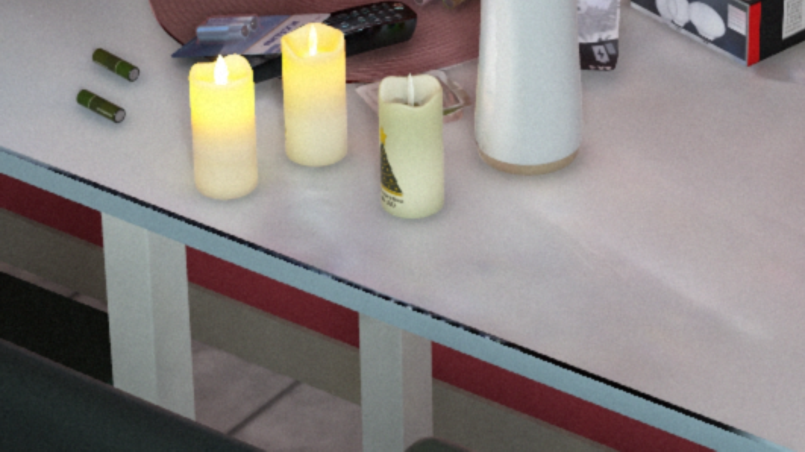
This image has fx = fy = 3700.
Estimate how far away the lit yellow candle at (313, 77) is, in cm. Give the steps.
True size ≈ 12.5 cm
Endpoints: (312, 23), (316, 166)
Size in pixels = √((316 - 312)² + (166 - 23)²) = 143 px
Distance = focal length × true size / size in pixels = 3700 × 12.5 / 143 = 323.4 cm
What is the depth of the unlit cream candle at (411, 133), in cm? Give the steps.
True size ≈ 12.2 cm
Endpoints: (411, 76), (411, 218)
Size in pixels = 218 - 76 = 142 px
Distance = focal length × true size / size in pixels = 3700 × 12.2 / 142 = 317.9 cm
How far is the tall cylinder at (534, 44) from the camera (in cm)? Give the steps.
True size ≈ 8.2 cm
Endpoints: (479, 44), (578, 44)
Size in pixels = 578 - 479 = 99 px
Distance = focal length × true size / size in pixels = 3700 × 8.2 / 99 = 306.5 cm
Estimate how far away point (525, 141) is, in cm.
307.1
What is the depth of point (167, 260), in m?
3.407
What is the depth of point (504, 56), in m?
3.040
